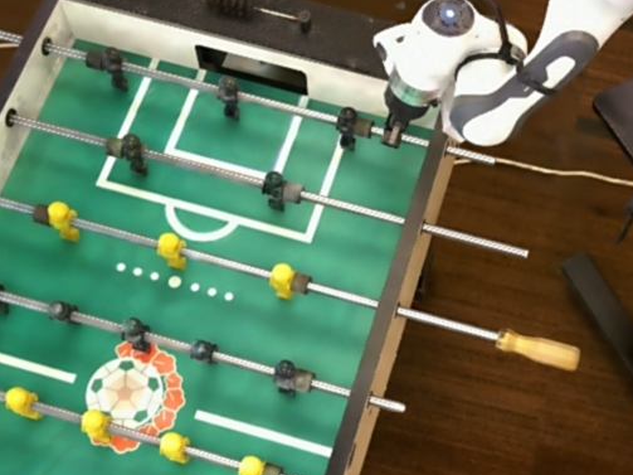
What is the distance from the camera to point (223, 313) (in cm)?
177.0

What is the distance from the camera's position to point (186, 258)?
1.816 meters

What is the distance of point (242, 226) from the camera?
1840 mm

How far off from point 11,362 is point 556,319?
4.298ft

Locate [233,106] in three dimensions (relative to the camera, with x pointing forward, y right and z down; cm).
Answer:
(188.8, -13.9, -22.1)

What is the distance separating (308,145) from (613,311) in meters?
0.936

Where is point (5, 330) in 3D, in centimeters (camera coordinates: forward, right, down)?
(177.1, -49.2, 14.9)

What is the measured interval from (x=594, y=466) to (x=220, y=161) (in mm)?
1115

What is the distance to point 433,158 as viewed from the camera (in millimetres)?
1758

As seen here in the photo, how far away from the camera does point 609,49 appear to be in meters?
2.878

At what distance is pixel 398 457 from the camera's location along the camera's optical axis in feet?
7.905

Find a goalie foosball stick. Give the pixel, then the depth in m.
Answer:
(95, 58), 1.890 m

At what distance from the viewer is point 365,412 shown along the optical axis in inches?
63.73

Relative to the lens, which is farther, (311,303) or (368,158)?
(368,158)

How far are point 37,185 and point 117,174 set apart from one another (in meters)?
0.135

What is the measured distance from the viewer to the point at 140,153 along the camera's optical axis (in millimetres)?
1809
